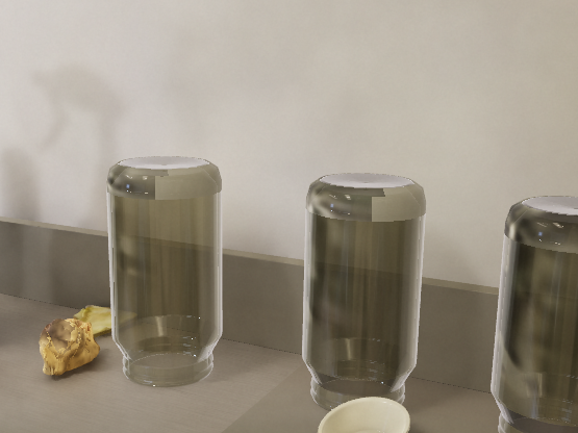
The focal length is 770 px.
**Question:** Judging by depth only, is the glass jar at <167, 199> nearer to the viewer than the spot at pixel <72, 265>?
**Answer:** Yes.

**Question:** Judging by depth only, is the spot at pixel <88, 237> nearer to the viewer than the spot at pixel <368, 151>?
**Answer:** No.

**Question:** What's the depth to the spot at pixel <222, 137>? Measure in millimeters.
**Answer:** 841 millimetres.

